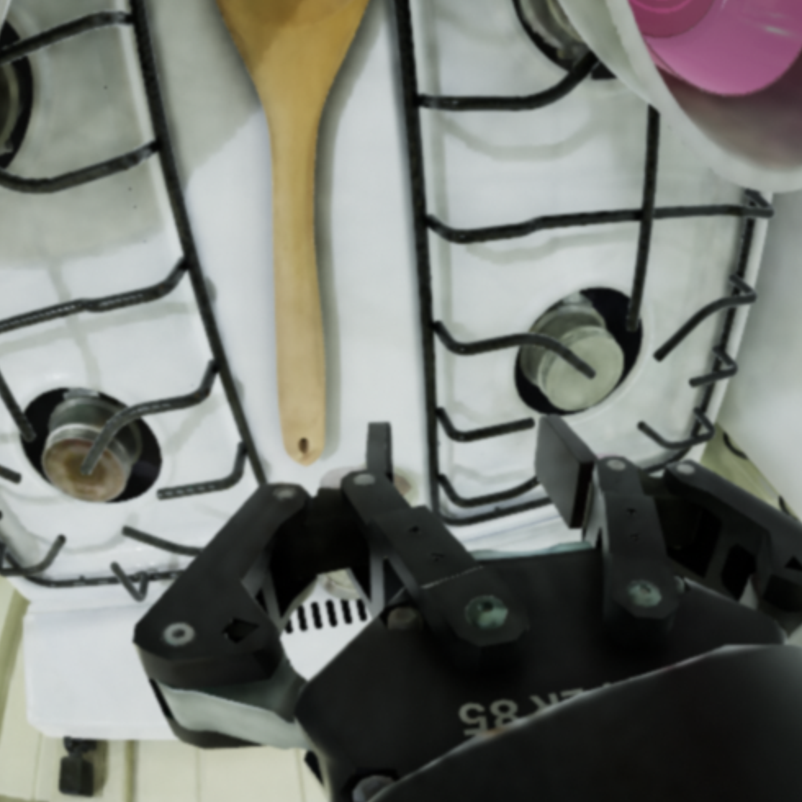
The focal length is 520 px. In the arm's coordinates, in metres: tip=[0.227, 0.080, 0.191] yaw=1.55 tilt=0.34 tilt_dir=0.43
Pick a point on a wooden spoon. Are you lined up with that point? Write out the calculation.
Wooden spoon: at (295, 15)
Spot straight below the gripper: (395, 301)
Offset right in the image: about -0.041 m
Offset up in the image: about 0.137 m
Image right, in the arm's axes = (cos(yaw), sin(yaw)) = (cos(1.55), sin(1.55)) = (0.021, 1.000)
Image up, in the arm's axes = (-sin(yaw), cos(yaw)) = (-1.000, 0.021)
Move = offset right * image right + offset up * image up = -0.041 * (0.021, 1.000) + 0.137 * (-1.000, 0.021) = (-0.138, -0.038) m
New position = tip + move = (0.227, 0.080) + (-0.138, -0.038) = (0.089, 0.042) m
Distance to move = sqrt((-0.138)^2 + (-0.038)^2) = 0.143 m
Lined up (within 0.02 m)? 0.143 >= 0.02, so no
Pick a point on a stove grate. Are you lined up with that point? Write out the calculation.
Stove grate: at (450, 103)
Spot straight below the gripper: (395, 301)
Offset right in the image: about 0.017 m
Offset up in the image: about 0.099 m
Image right, in the arm's axes = (cos(yaw), sin(yaw)) = (cos(1.55), sin(1.55)) = (0.021, 1.000)
Image up, in the arm's axes = (-sin(yaw), cos(yaw)) = (-1.000, 0.021)
Move = offset right * image right + offset up * image up = 0.017 * (0.021, 1.000) + 0.099 * (-1.000, 0.021) = (-0.099, 0.019) m
New position = tip + move = (0.227, 0.080) + (-0.099, 0.019) = (0.128, 0.099) m
Distance to move = sqrt((-0.099)^2 + 0.019^2) = 0.101 m
Lined up (within 0.02 m)? 0.101 >= 0.02, so no
